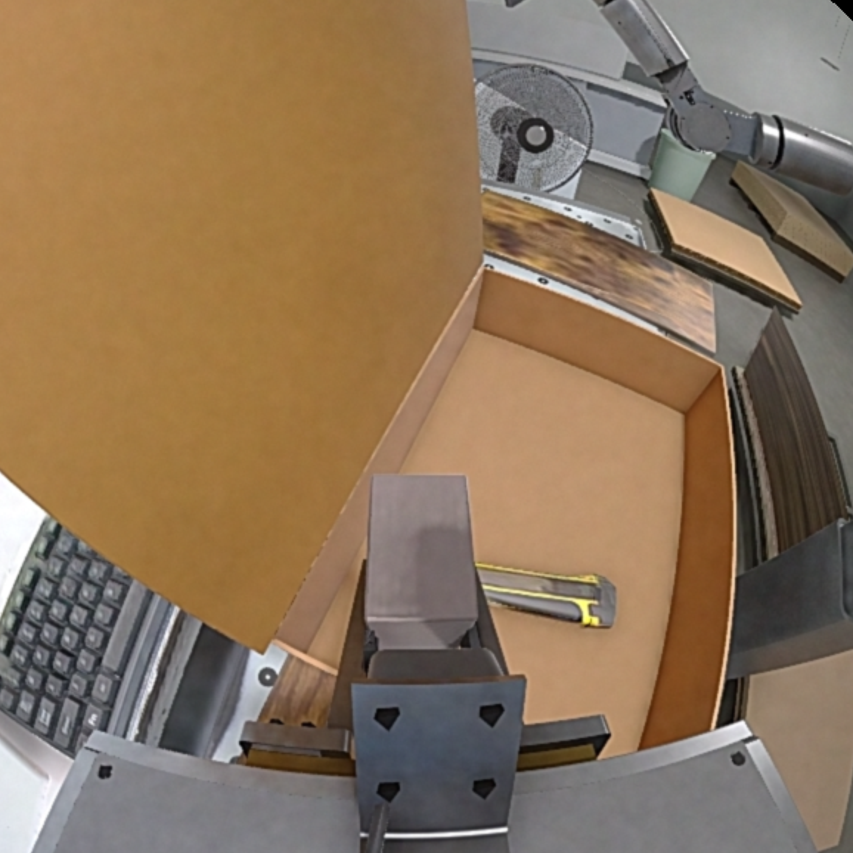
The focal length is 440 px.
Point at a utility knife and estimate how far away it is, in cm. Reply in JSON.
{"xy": [574, 605], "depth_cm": 28.4}
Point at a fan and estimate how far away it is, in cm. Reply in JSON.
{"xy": [546, 114], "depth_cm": 89.7}
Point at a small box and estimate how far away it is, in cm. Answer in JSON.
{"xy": [436, 577], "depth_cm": 12.9}
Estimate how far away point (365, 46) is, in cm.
12.8
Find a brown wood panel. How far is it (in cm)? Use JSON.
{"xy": [523, 236], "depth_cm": 74.9}
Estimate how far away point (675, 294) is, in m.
0.695
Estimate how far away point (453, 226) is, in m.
0.280
